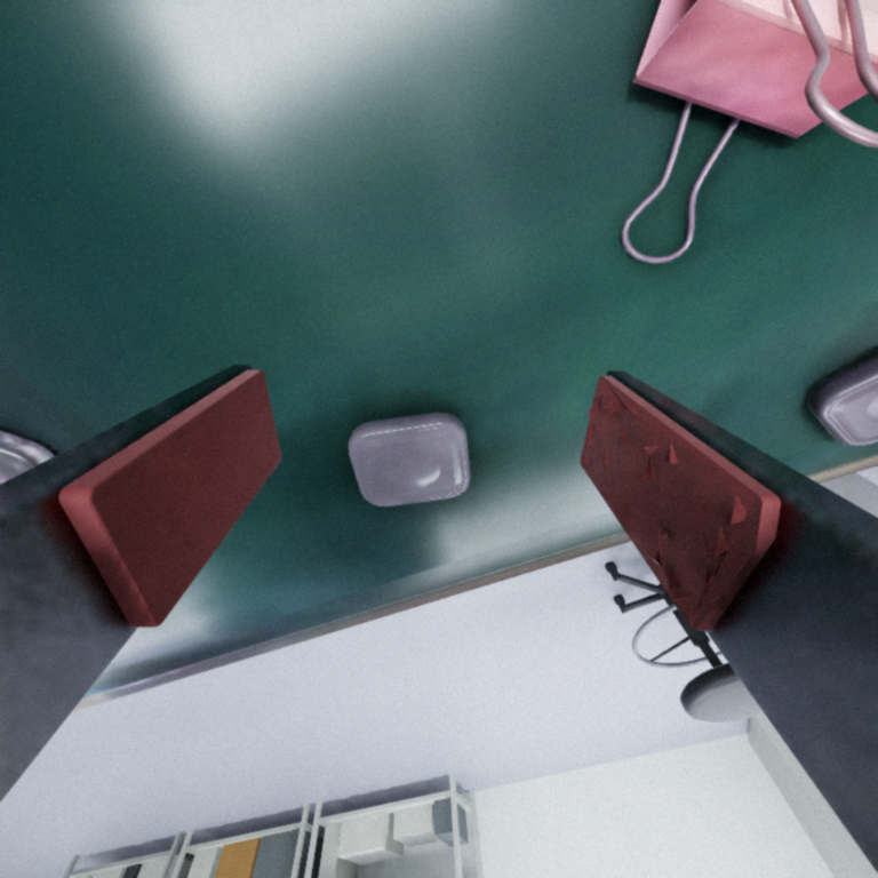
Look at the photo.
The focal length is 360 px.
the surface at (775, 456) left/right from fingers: 16 cm right
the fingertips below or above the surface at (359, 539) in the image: above
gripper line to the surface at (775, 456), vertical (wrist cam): 5 cm down
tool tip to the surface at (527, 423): 8 cm
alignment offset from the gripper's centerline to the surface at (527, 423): 4 cm right, 3 cm down
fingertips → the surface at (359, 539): 12 cm
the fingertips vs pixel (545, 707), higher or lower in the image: higher
